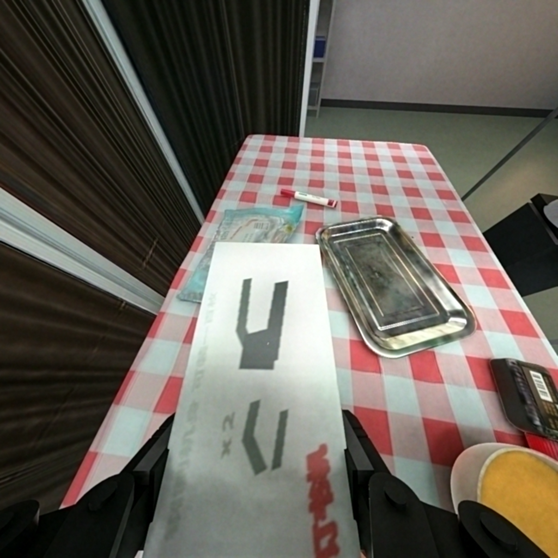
Q1. what depth is the silver metal tray located at (x=389, y=265) at
Report lengths in inches. No need to be exact. Digits only.
A1. 12

Q2. what depth is the black bottle located at (x=532, y=384) at
Report lengths in inches. No need to be exact. Digits only.
A2. 8

Q3. what depth is the white cardboard box located at (x=235, y=438) at
Report lengths in inches. No need to be exact. Digits only.
A3. 2

Q4. what depth is the surface at (x=546, y=375) at
Report lengths in inches. No need to be exact. Digits only.
A4. 8

Q5. what depth is the surface at (x=460, y=465) at
Report lengths in inches. No need to be exact. Digits only.
A5. 6

